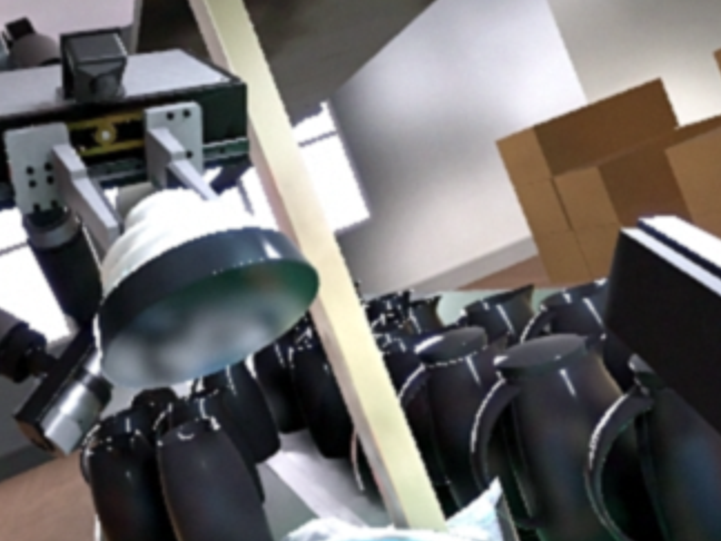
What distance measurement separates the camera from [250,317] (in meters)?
0.21

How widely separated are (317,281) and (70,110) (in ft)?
0.49

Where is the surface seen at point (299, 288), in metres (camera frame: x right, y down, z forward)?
(-0.023, 0.005, 0.213)

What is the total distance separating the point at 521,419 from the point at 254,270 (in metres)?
0.48

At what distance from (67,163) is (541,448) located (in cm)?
49.6

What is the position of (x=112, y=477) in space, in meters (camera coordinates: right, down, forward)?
(-0.352, 0.285, 0.856)

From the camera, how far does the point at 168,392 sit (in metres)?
1.20

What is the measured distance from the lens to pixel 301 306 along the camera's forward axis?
22.8cm

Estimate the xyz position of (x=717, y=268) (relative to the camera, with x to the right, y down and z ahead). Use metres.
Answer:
(0.032, -0.001, 0.073)

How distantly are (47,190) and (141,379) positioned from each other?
0.376 feet

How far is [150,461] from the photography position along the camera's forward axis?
892 millimetres

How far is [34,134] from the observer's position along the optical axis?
0.25 metres

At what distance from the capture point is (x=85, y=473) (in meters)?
1.08

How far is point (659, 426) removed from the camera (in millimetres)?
519

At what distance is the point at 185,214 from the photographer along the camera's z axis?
202 mm

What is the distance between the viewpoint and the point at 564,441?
61.0 cm
